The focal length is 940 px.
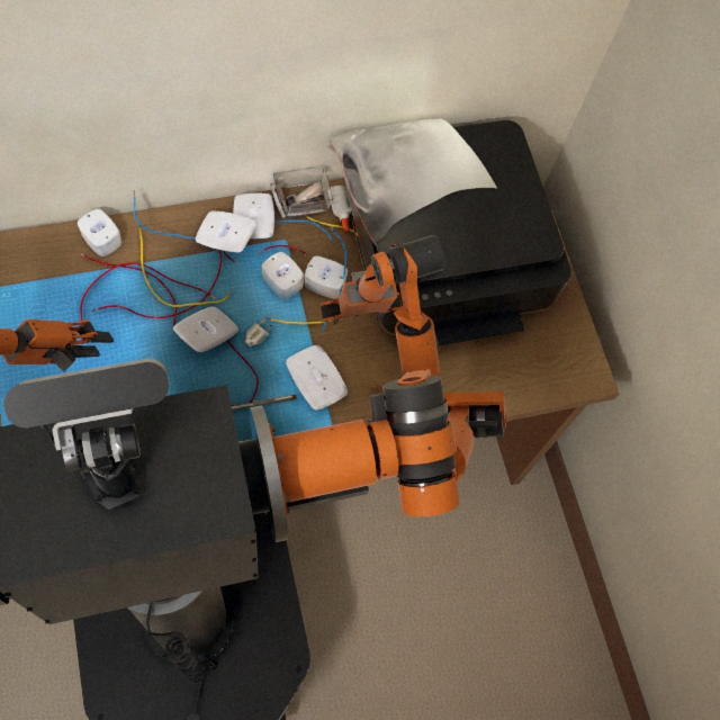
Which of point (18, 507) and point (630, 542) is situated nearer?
point (18, 507)

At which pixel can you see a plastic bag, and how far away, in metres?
(376, 186), 1.842 metres

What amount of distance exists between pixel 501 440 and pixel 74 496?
1.724 metres

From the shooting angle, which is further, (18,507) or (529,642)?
(529,642)

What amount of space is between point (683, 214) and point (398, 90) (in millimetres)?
587

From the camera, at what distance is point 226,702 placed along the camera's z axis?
1.933 m

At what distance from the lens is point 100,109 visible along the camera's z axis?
5.525 ft

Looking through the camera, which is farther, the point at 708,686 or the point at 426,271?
the point at 708,686

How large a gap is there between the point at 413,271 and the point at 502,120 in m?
0.731

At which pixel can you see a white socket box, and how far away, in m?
[277,268], 1.898 m

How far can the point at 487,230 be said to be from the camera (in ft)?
6.065

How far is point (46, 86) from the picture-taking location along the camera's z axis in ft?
5.244

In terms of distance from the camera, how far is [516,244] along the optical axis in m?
1.841

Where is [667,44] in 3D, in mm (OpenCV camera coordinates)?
(542, -556, 1663)

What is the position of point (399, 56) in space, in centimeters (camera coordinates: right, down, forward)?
(7.4, -56.1, 174.7)

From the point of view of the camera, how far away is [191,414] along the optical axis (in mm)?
1078

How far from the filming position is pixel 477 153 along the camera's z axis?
1.920 m

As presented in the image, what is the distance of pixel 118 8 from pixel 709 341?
1.160 meters

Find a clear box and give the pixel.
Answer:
(295, 210)

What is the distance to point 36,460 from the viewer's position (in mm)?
1041
